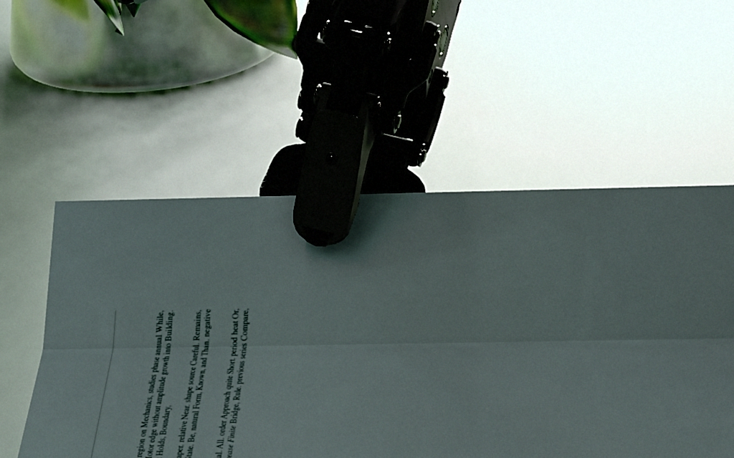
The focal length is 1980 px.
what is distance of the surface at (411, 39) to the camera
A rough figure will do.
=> The distance from the camera to the surface at (411, 39) is 0.71 m.
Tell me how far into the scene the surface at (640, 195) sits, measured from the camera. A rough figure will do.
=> The surface at (640, 195) is at a depth of 0.71 m.
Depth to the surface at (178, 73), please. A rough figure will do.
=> The depth of the surface at (178, 73) is 1.20 m.
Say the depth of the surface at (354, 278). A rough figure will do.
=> From the viewpoint of this photo, the surface at (354, 278) is 0.71 m away.
